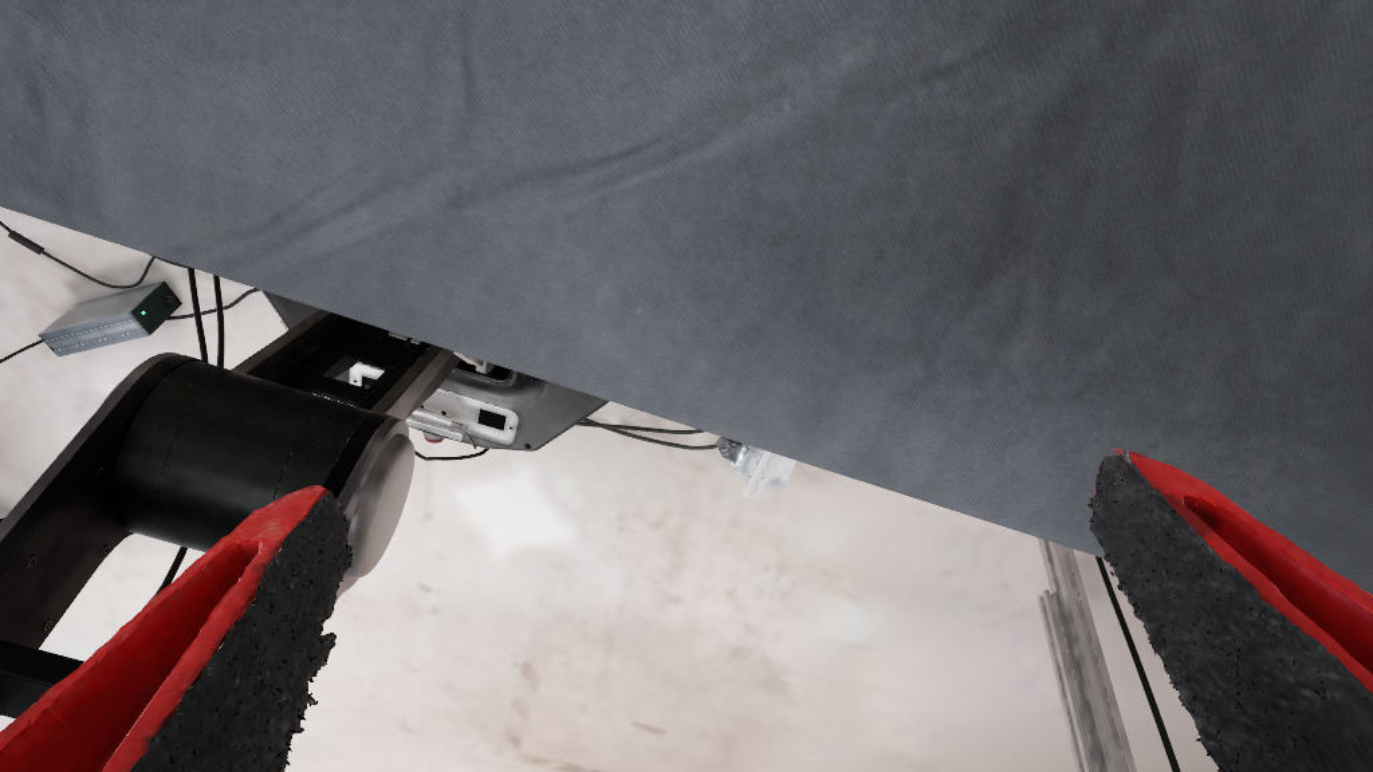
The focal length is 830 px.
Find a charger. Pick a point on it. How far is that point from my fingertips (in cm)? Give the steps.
Where the fingertips would meet: at (721, 536), depth ≈ 10.3 cm
Charger: at (85, 334), depth ≈ 145.1 cm
Ahead = object depth − fingertip depth = 145.1 − 10.3 = 134.8 cm
Right of the fingertips ≈ -105.9 cm
Down from the fingertips ≈ -10.9 cm
Total distance = √(ahead² + right² + down²) = √(134.8² + (-105.9)² + (-10.9)²) = 171.8 cm
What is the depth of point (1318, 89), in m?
0.19
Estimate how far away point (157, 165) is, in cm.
24.3
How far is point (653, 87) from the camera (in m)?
0.21
